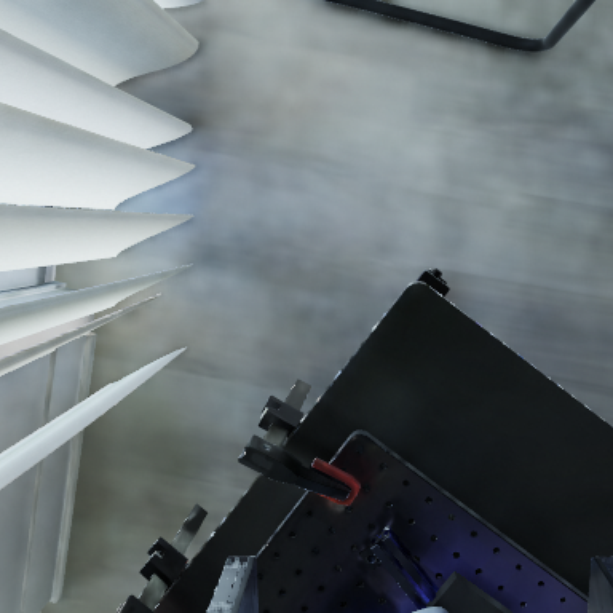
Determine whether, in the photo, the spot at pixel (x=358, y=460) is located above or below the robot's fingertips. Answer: above
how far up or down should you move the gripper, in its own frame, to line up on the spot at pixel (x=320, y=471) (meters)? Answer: down 0.131 m
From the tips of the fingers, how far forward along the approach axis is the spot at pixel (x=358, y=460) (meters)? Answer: 0.381 m
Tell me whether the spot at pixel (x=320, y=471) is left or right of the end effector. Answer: left
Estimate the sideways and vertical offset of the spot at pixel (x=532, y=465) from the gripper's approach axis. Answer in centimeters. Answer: right 13.8 cm; down 13.0 cm
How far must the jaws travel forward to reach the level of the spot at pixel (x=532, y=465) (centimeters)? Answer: 38.7 cm
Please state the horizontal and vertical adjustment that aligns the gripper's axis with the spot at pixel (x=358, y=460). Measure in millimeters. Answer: left 18 mm; down 123 mm
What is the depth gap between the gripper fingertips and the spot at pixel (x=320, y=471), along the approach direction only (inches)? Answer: 14.8 in
